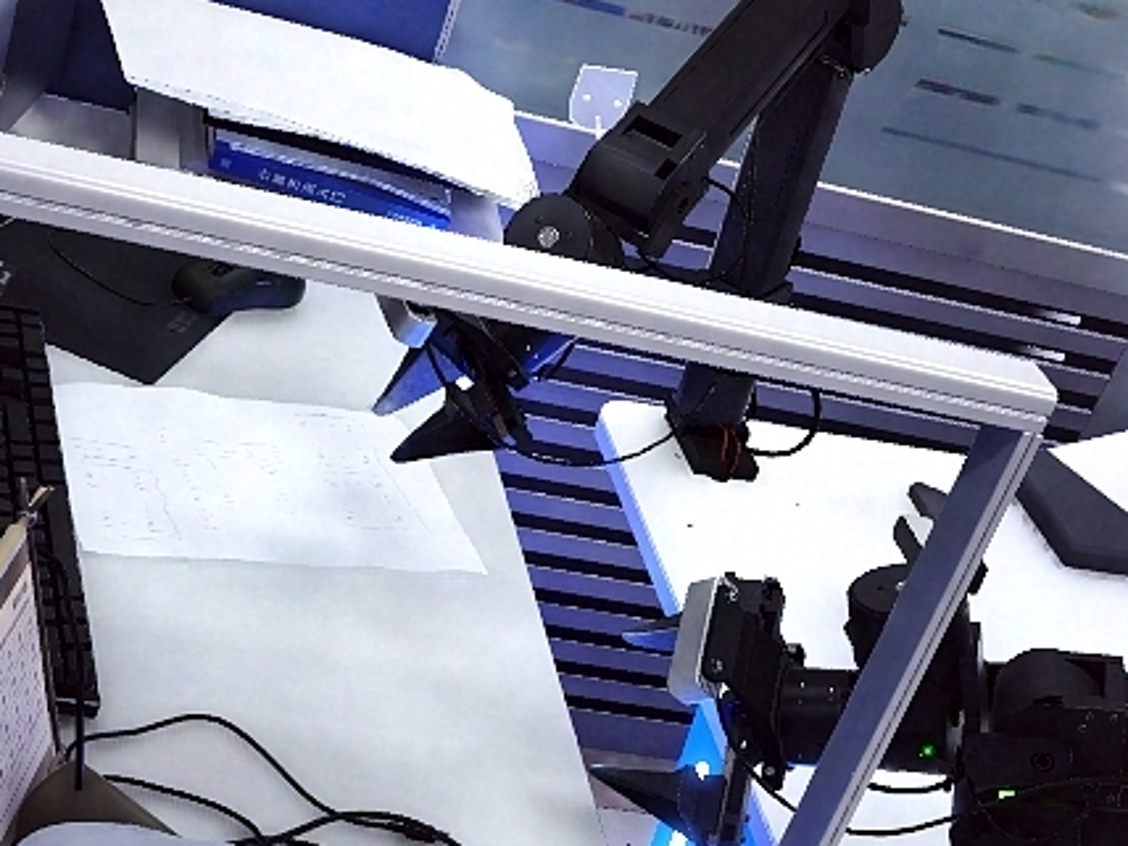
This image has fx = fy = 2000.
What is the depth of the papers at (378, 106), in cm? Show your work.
Physical span ≈ 40.0 cm
Edges: (108, 23), (526, 152)
Span in pixels = √((526 − 108)² + (152 − 23)²) = 437 px
Distance = focal length × physical span ÷ span in pixels = 2000 × 40.0 ÷ 437 = 183.1 cm
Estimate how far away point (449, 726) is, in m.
1.267
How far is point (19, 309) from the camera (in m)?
1.476
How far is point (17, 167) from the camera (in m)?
0.707
